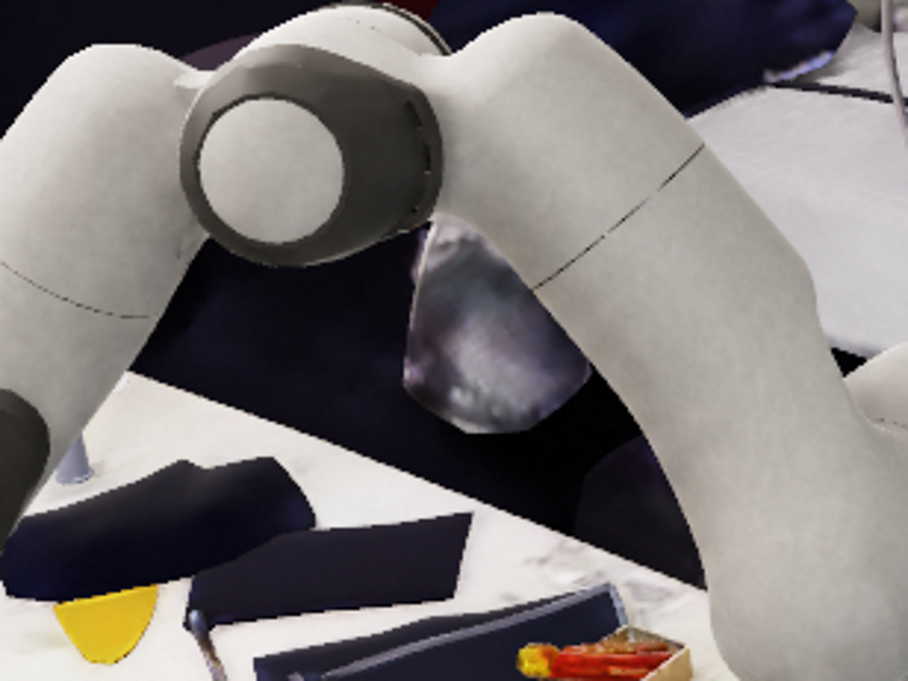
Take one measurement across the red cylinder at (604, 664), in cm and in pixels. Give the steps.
Actual span ≈ 9.1 cm
Endpoints: (519, 659), (657, 668)
Span in pixels = √((657 - 519)² + (668 - 659)²) = 138 px
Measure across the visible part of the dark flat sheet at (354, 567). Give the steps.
Actual span ≈ 19.4 cm
Endpoints: (189, 591), (462, 553)
Span in pixels = √((462 - 189)² + (591 - 553)²) = 276 px
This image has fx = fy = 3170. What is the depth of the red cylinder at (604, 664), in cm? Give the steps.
Distance from the camera = focal length · actual span / span in pixels = 3170 · 9.1 / 138 = 209.0 cm
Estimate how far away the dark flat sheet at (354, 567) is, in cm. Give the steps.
Distance from the camera = focal length · actual span / span in pixels = 3170 · 19.4 / 276 = 222.8 cm
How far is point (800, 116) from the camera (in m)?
2.982
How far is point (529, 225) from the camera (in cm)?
148.3
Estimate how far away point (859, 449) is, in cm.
146.7
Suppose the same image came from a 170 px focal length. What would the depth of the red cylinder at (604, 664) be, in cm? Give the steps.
Distance from the camera = focal length · actual span / span in pixels = 170 · 9.1 / 138 = 11.2 cm
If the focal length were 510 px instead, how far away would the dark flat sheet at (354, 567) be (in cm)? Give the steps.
Distance from the camera = focal length · actual span / span in pixels = 510 · 19.4 / 276 = 35.8 cm
